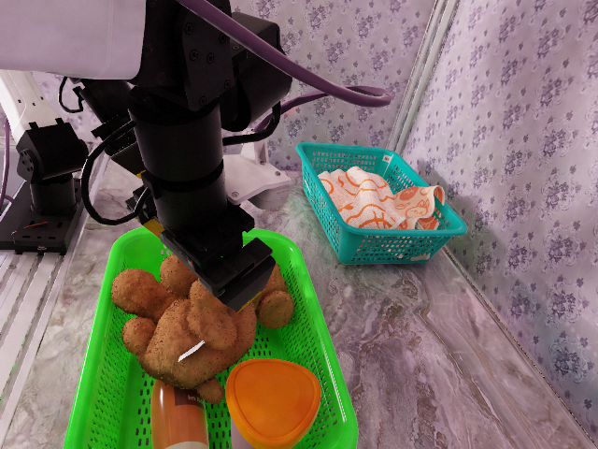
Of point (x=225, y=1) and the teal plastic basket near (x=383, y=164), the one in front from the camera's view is point (x=225, y=1).
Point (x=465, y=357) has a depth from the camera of 0.649 metres.
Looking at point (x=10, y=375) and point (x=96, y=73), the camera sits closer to point (x=96, y=73).
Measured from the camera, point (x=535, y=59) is 0.724 metres away.
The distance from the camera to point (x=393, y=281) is 0.773 metres.
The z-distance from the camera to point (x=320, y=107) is 1.039 metres.
